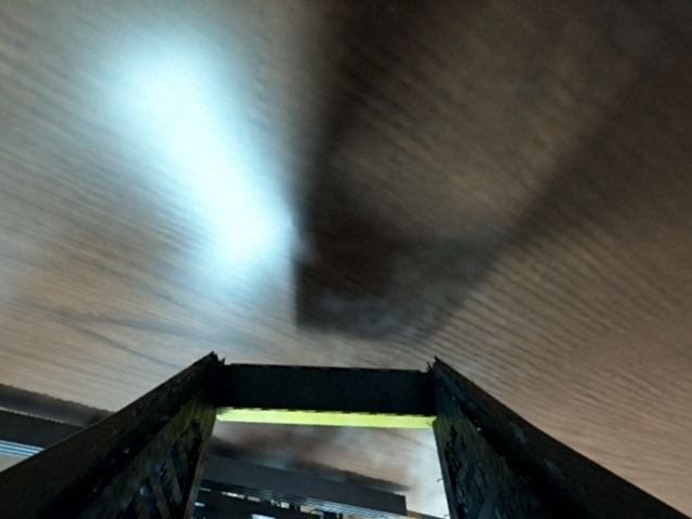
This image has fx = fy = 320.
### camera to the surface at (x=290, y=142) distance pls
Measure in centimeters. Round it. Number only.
8

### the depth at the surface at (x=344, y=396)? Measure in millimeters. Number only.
86

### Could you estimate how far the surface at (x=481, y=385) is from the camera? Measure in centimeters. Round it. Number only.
18

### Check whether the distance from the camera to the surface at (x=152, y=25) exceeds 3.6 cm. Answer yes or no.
yes

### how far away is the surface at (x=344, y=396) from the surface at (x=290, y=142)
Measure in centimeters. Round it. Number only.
7

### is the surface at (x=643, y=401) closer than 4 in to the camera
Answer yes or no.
no

